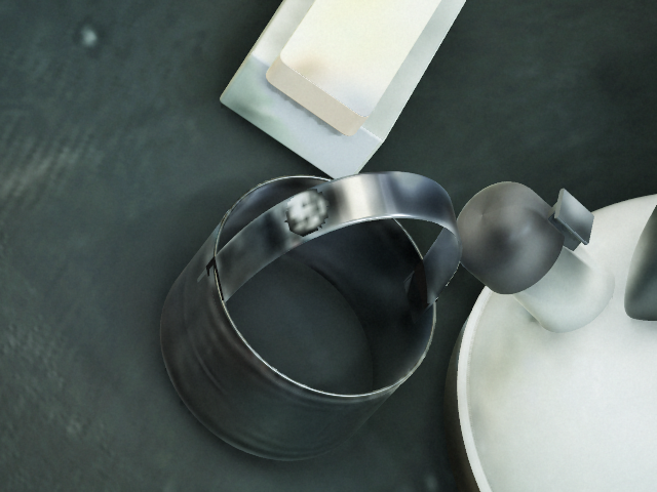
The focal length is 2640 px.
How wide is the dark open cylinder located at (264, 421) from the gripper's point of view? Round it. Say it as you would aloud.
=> Two inches
